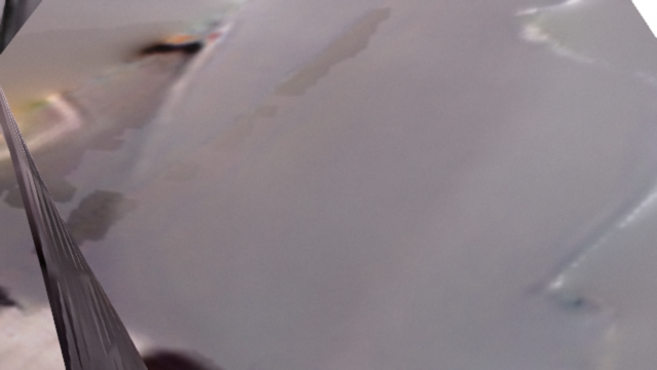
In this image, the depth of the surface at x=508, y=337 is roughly 0.377 meters.
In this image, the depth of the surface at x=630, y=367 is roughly 0.362 meters.
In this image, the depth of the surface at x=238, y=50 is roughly 0.511 meters.
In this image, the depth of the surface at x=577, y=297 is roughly 0.385 meters.
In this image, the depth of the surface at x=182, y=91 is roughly 0.495 meters.
